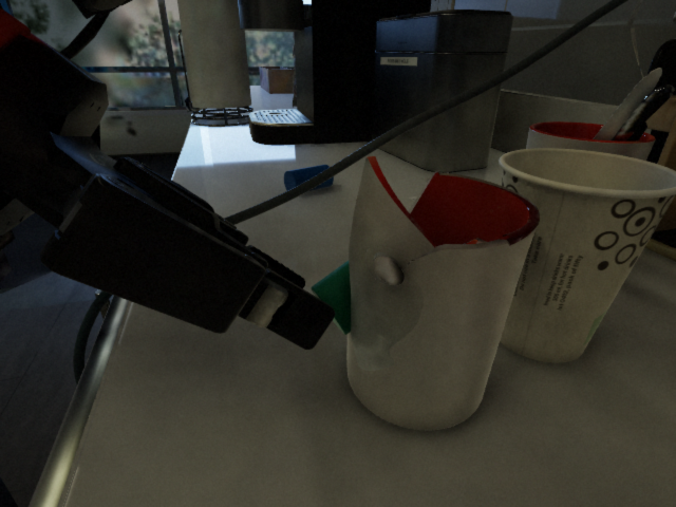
Operator: Tell me how far into the scene the red white mug seen at (465, 292) sits, measured from the camera. Measure in inches.
Robot: Close to 6.1 inches.
Operator: Tell me how far into the scene the drip tray seen at (288, 133) sits, measured from the camera. Measure in inches.
Robot: Close to 30.3 inches.
Operator: Tell me how far into the scene the surface at (482, 419) sits, measured from the camera. Measure in inches.
Robot: Close to 8.0 inches.
Operator: Tell me how far into the scene the grey cord seen at (376, 143) sits, measured from the camera. Measure in inches.
Robot: Close to 13.5 inches.
Operator: Tell me how far into the scene the drip plate seen at (256, 117) sits, measured from the camera. Measure in inches.
Robot: Close to 32.3 inches.
